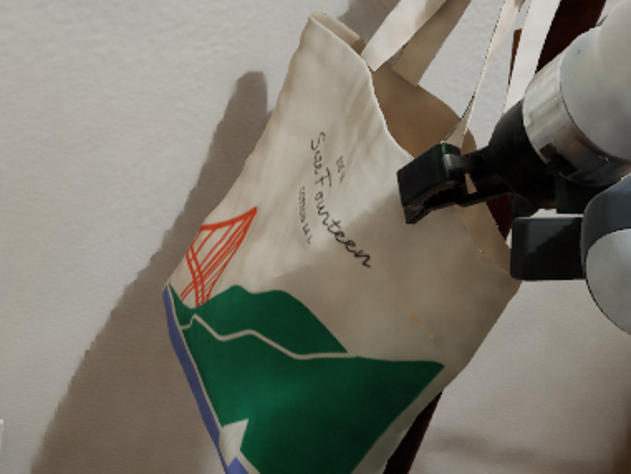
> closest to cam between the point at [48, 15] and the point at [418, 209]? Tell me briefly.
The point at [418, 209].
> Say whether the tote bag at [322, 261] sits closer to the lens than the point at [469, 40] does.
yes
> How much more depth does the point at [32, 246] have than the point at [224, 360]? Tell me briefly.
Roughly 23.2 cm.
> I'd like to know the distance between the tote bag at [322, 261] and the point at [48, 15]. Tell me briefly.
approx 37.5 cm
